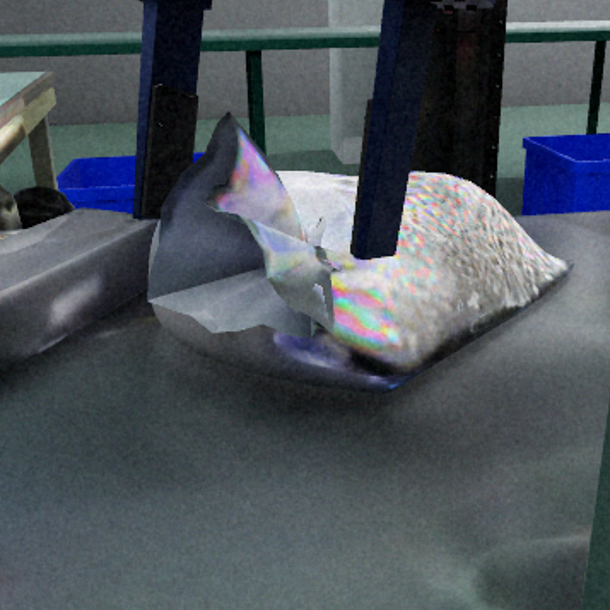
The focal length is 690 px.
Q: Depth-wise, the surface at (405, 306) or the surface at (260, 494): which comes first?
A: the surface at (260, 494) B: the surface at (405, 306)
A: A
Q: How distant is the surface at (146, 129) from the surface at (260, 494)?
A: 5.9 centimeters B: 13.9 centimeters C: 9.1 centimeters
A: B
Q: Could you estimate how far the surface at (96, 398) is from the camera?
A: 29.7 centimeters B: 58.0 centimeters
A: A
Q: At what distance from the camera does the surface at (176, 492) appear?
A: 48.9 centimeters B: 98.8 centimeters C: 24.2 centimeters
A: C
